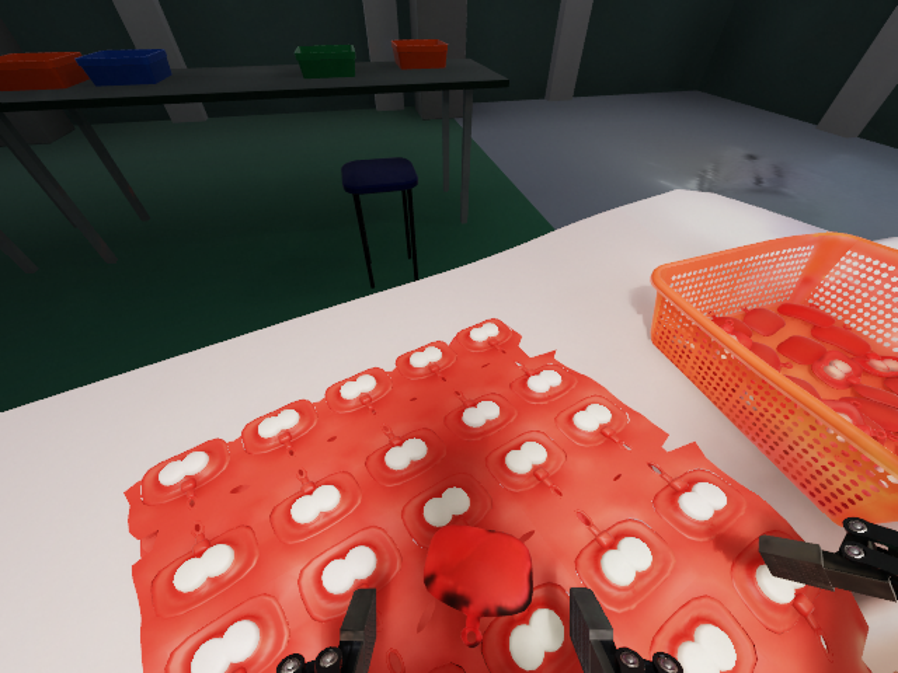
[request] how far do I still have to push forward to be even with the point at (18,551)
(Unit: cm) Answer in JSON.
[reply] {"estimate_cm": 13.7}
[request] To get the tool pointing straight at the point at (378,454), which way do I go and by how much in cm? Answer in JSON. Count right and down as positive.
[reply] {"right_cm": -5.5, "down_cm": -1.9}
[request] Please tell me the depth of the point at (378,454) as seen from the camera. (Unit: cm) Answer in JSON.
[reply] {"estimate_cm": 22.9}
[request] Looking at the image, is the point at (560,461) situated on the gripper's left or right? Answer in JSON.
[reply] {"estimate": "right"}
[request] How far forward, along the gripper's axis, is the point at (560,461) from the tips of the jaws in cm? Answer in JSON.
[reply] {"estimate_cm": 9.8}
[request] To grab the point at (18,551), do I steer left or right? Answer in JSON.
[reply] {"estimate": "left"}
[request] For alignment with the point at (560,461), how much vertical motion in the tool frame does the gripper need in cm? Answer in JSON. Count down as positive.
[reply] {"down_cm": -1.7}
